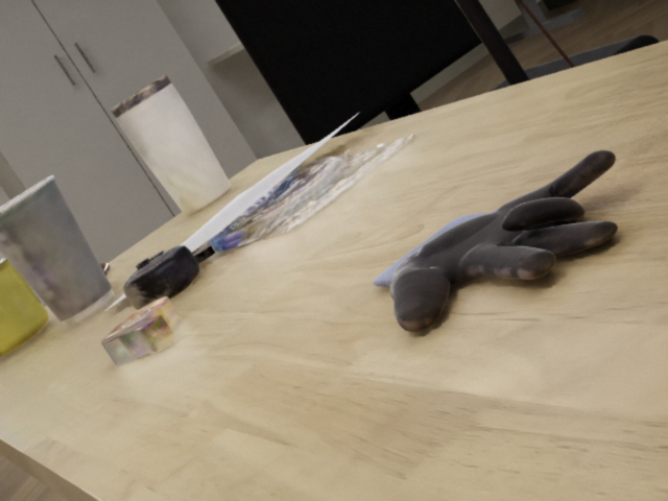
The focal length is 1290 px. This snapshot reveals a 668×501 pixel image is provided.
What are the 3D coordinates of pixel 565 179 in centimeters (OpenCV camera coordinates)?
(11.6, -3.6, 64.7)

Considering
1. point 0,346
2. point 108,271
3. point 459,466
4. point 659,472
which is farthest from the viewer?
point 108,271

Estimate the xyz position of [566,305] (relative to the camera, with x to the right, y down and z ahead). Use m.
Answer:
(0.099, 0.023, 0.553)

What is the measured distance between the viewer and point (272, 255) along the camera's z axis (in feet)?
3.405

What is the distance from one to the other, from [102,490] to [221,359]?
14.1 cm

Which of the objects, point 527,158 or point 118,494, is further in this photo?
point 527,158

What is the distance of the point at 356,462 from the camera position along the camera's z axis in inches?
20.72

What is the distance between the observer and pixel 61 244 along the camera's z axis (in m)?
1.276

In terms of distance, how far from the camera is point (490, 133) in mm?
983

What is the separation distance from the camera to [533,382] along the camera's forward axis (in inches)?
19.55

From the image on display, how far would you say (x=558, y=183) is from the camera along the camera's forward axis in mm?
652

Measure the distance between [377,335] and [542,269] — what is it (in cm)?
12.1

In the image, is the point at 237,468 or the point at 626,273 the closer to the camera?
the point at 626,273

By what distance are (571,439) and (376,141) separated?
0.852m

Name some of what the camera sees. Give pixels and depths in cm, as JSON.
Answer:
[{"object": "white tumbler", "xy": [156, 120], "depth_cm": 152.2}, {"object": "black glove", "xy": [476, 238], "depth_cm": 67.6}, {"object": "grey cup", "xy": [24, 237], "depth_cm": 126.4}, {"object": "small tape roll", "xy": [146, 334], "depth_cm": 94.9}]

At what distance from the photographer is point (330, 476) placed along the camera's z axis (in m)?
0.529

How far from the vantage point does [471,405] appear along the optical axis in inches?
20.14

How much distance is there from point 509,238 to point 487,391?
150 mm
